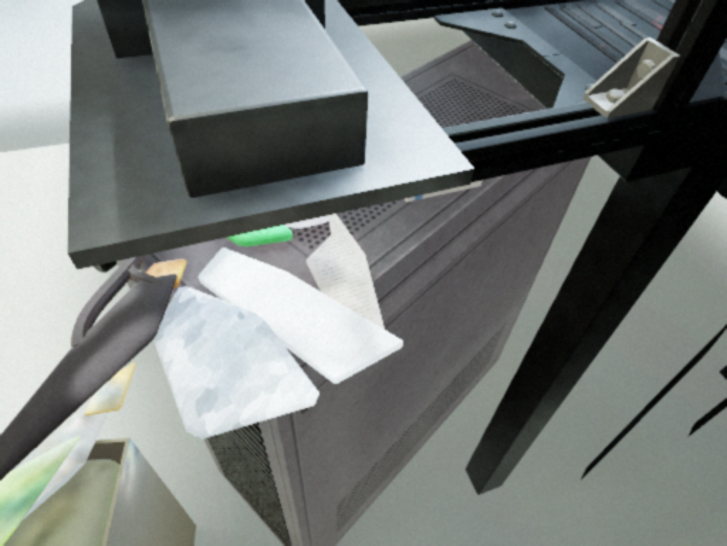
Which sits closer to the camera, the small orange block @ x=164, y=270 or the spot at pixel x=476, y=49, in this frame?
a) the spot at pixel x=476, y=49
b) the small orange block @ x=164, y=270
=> b
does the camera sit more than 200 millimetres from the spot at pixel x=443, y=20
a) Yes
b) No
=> a
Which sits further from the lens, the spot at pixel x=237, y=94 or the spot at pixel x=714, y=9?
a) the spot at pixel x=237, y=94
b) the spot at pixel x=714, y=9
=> b
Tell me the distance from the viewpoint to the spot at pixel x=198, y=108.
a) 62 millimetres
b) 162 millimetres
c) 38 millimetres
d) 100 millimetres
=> b
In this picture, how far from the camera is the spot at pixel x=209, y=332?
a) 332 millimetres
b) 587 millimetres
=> a
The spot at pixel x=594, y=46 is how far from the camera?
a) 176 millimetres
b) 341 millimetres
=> b
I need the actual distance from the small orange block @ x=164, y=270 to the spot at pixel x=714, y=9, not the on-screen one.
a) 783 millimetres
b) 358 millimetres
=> b
